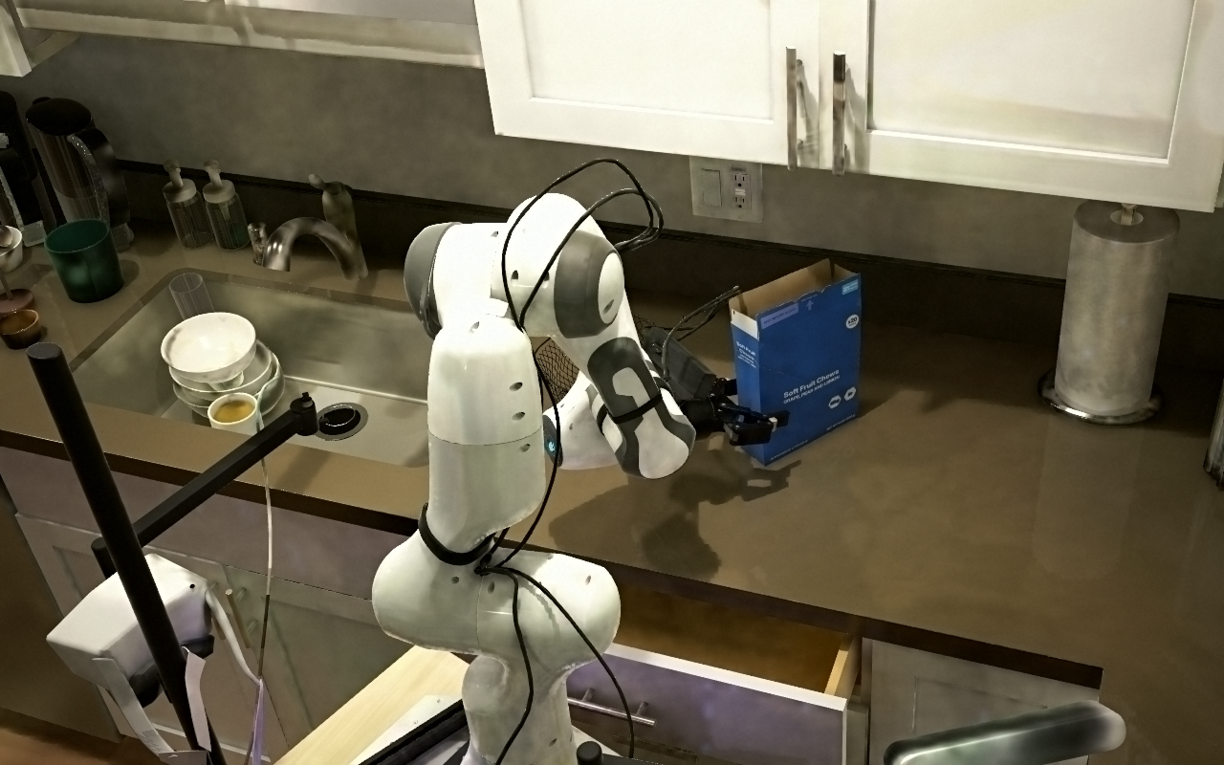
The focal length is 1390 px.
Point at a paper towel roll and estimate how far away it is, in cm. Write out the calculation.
Position in the image: (1138, 273)
Endpoints: (1063, 303), (1164, 315)
Span in pixels = sqrt((1164 - 1063)**2 + (315 - 303)**2) = 102 px
True span ~ 13.0 cm
Distance from the camera = focal length * true span / span in pixels = 1390 * 13.0 / 102 = 177.2 cm
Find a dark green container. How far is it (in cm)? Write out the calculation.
Position in the image: (88, 261)
Endpoints: (73, 220), (95, 302)
Span in pixels = sqrt((95 - 73)**2 + (302 - 220)**2) = 85 px
True span ~ 15.3 cm
Distance from the camera = focal length * true span / span in pixels = 1390 * 15.3 / 85 = 250.2 cm
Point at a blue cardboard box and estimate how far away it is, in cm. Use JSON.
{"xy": [788, 365], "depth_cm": 188.0}
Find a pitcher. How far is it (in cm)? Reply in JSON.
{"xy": [81, 147], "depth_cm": 241.5}
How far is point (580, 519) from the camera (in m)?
1.90
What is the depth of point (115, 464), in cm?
212.6
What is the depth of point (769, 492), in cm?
190.9
